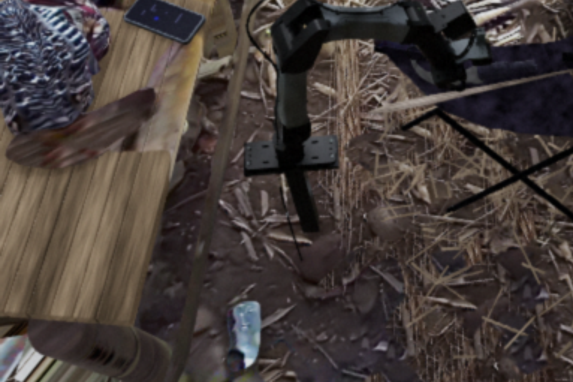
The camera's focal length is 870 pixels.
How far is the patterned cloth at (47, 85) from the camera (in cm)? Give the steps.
Actual size ≈ 24.2 cm
Edge pixels: (47, 7), (47, 128)
Size in pixels = 128 - 7 = 121 px
Distance = focal length * actual size / size in pixels = 870 * 24.2 / 121 = 174.0 cm
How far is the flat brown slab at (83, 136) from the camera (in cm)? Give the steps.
Actual size ≈ 27.0 cm
Edge pixels: (14, 162), (150, 112)
Size in pixels = sqrt((150 - 14)^2 + (162 - 112)^2) = 145 px
Distance = focal length * actual size / size in pixels = 870 * 27.0 / 145 = 162.0 cm
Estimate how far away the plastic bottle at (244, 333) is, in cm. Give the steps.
Actual size ≈ 15.9 cm
Edge pixels: (244, 301), (244, 368)
Size in pixels = 368 - 301 = 67 px
Distance = focal length * actual size / size in pixels = 870 * 15.9 / 67 = 206.5 cm
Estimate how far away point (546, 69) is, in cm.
202.0
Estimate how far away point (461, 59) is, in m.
1.814
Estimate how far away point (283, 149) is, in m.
1.849
